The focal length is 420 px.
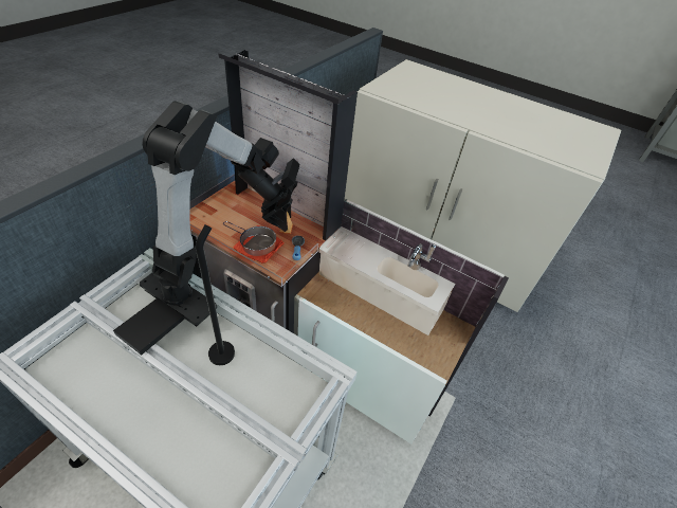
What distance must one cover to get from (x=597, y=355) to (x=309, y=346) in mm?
1354

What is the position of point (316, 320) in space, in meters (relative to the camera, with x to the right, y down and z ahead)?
(-0.064, 0.194, 1.231)

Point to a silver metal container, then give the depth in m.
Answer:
(259, 243), 1.181 m

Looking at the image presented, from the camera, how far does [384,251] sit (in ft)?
4.00

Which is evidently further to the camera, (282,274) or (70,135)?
(70,135)

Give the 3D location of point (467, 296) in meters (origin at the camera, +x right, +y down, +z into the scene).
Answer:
(0.355, 0.118, 1.157)

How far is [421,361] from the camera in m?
1.11

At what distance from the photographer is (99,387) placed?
2.982 feet

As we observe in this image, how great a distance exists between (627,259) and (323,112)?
1.92m

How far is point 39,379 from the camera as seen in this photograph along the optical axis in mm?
910

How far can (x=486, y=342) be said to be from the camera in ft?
5.60

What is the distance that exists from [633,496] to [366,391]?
3.024 ft

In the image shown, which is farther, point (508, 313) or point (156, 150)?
point (508, 313)

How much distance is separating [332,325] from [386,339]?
0.16 m

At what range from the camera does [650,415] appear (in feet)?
5.07

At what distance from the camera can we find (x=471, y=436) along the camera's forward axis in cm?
143.1

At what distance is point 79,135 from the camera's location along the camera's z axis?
2.48 meters
